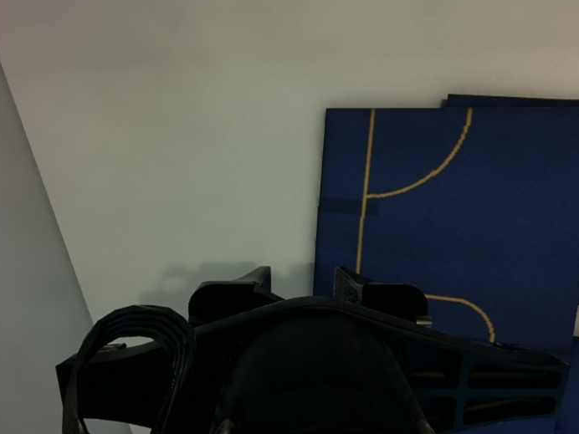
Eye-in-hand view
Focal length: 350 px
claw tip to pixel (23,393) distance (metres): 0.222
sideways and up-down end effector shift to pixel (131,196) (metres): left by 0.133, up by 0.039
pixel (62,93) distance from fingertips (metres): 0.249
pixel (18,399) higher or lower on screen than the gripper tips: lower
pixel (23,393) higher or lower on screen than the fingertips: lower
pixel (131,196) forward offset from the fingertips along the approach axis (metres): 0.089
